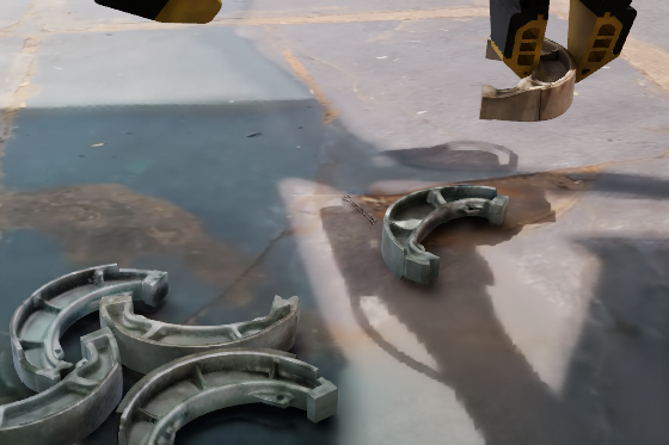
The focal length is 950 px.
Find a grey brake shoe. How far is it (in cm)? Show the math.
Position in the image: (208, 383)
Endpoints: (117, 408), (322, 377)
Size in pixels = sqrt((322 - 117)**2 + (408 - 377)**2) = 207 px
True size ~ 11.3 cm
Depth = focal length * true size / size in pixels = 950 * 11.3 / 207 = 51.9 cm
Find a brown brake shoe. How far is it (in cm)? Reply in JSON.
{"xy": [509, 105], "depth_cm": 62.7}
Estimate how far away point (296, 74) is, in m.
1.00
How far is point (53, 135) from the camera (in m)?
0.88
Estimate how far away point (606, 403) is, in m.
0.53
